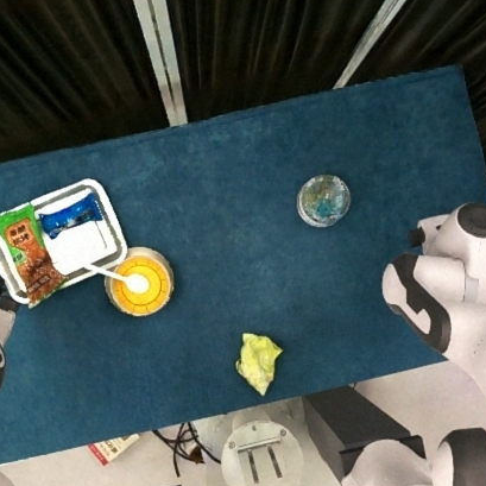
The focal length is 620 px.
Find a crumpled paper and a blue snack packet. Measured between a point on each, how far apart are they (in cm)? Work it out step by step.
Crumpled paper: at (258, 367), depth ≈ 123.2 cm
Blue snack packet: at (92, 210), depth ≈ 123.9 cm
Difference in the image plane ≈ 45.8 cm
Depth difference = 123.9 - 123.2 = 0.7 cm
Straight-line distance = √(difference in the image plane² + depth difference²) = √(45.8² + 0.7²) = 45.8 cm
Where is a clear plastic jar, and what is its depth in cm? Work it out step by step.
Location: (330, 195)
Edges: (298, 200), (350, 200)
Size in the image = 350 - 298 = 52 px
Real size ≈ 10.1 cm
Distance = focal length × real size / size in the image = 620 × 10.1 / 52 = 120.4 cm
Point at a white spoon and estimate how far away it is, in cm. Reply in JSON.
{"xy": [138, 283], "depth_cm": 121.7}
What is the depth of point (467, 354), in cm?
76.5
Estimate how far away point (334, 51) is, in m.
1.49
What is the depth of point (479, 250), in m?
0.94
